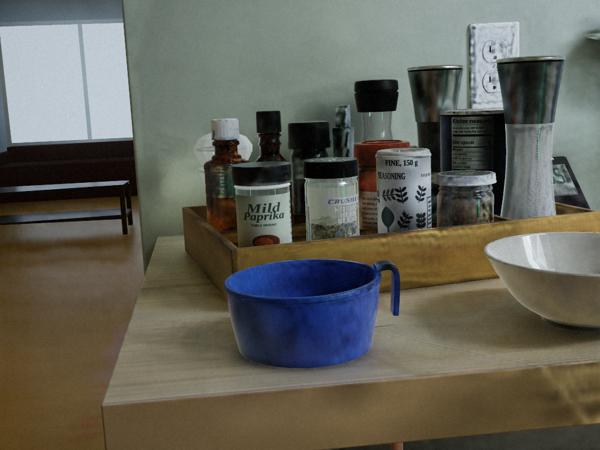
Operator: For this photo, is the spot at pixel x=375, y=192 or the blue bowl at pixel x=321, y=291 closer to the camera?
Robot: blue bowl at pixel x=321, y=291
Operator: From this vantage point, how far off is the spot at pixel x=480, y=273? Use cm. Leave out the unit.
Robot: 67.0
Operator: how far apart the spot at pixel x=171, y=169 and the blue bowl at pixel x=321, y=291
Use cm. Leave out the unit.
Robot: 44.7
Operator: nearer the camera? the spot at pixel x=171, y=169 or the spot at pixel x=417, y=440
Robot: spot at pixel x=417, y=440
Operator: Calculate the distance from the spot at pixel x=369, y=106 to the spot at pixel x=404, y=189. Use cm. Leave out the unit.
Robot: 21.1
